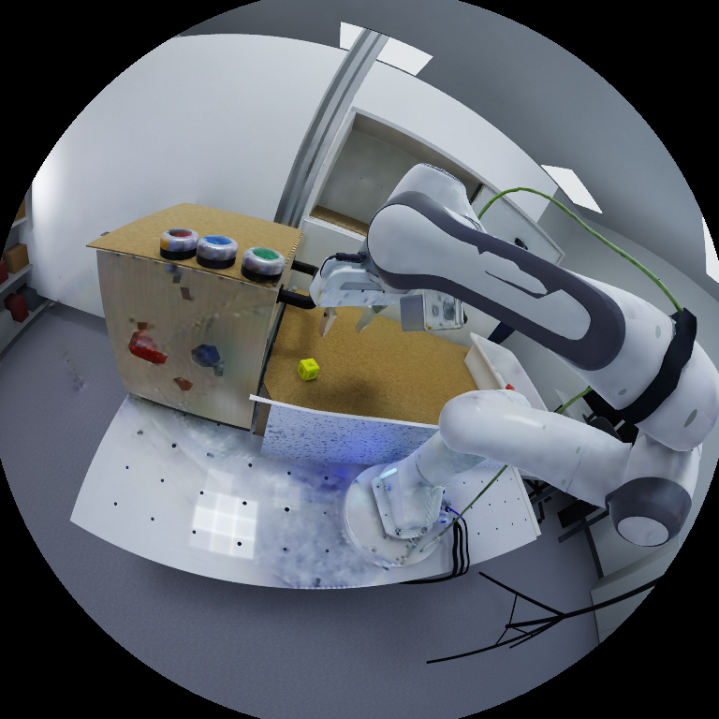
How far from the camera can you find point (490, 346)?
3.282ft

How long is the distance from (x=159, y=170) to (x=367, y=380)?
4.518ft

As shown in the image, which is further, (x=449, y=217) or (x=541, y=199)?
(x=541, y=199)

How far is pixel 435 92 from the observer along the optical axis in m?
0.638

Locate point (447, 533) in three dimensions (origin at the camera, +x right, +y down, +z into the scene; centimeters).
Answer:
(25.7, 50.4, 59.7)

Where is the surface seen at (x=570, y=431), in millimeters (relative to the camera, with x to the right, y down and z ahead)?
(306, 104, 274)

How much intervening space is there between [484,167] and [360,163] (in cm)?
59.6

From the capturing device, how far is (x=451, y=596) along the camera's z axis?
1.029 metres

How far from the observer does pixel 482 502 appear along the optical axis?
724 millimetres

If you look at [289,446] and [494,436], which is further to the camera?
[289,446]

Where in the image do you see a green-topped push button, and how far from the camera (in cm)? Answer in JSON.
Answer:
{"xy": [248, 269], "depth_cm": 35.0}

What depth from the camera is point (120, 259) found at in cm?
28.5

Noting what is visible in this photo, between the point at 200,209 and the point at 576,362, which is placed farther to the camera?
the point at 200,209

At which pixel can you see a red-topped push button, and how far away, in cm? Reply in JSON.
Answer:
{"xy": [187, 242], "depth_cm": 31.7}

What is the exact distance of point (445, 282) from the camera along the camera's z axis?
19.6 cm

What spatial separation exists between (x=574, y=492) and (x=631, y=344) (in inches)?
10.27

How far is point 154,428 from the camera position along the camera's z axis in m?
0.484

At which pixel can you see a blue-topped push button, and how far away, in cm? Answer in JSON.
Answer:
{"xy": [226, 256], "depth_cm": 34.3}

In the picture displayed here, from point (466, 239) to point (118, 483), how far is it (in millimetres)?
739

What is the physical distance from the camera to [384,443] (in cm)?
62.2
